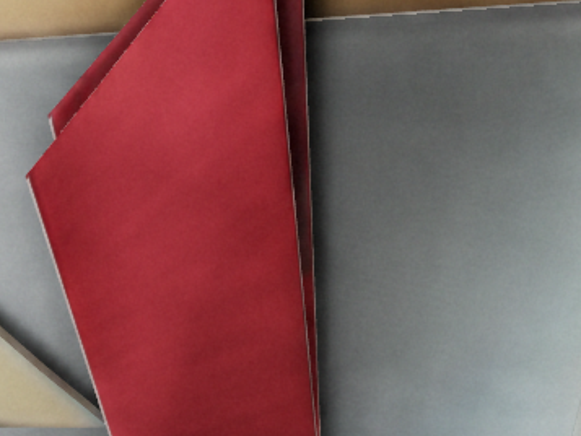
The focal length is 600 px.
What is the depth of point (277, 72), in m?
0.070
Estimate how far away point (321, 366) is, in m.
0.107
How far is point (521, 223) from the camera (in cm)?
9.2
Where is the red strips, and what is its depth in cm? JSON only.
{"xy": [196, 196], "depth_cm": 7.6}
